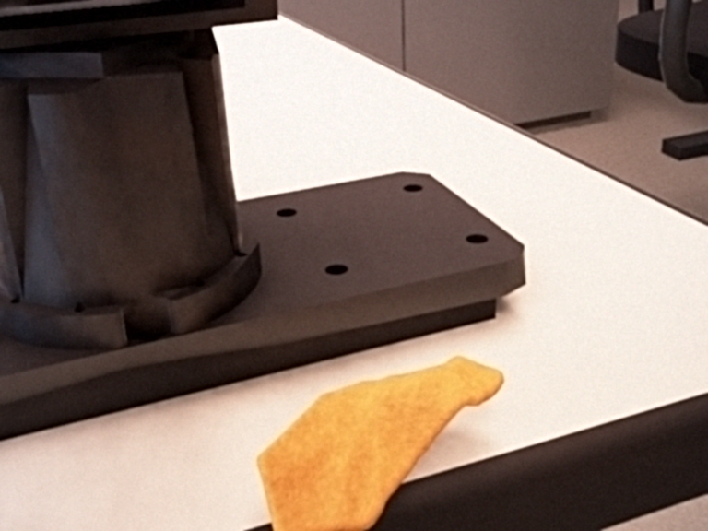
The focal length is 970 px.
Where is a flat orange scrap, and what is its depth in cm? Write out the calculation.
Position in the image: (309, 477)
Opposite edges: (330, 390), (409, 472)
Apparent size = sqrt((409 - 330)**2 + (472 - 390)**2) = 114 px
Physical size ~ 2.4 cm
Depth = focal length * physical size / apparent size = 970 * 2.4 / 114 = 20.4 cm
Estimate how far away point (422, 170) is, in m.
0.351
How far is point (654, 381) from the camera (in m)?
0.225
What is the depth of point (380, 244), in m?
0.256
